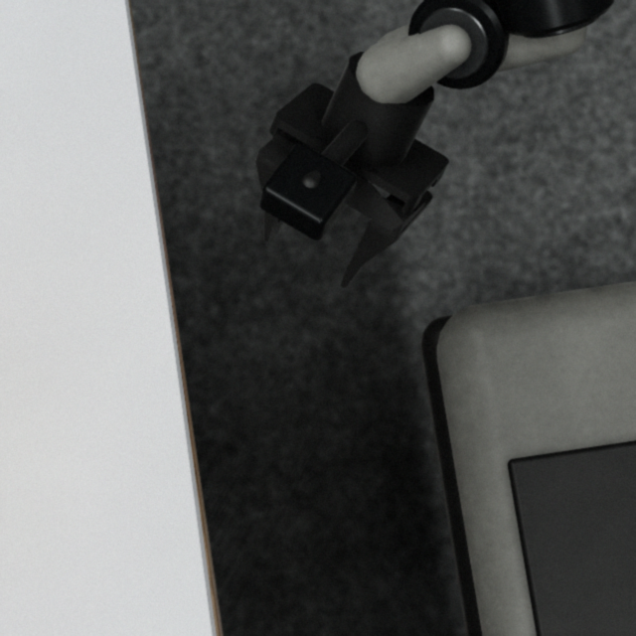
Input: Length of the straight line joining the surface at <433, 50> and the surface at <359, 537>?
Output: Roughly 66 centimeters.
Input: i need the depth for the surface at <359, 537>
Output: Roughly 139 centimeters.
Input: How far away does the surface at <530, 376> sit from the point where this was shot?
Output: Roughly 123 centimeters.
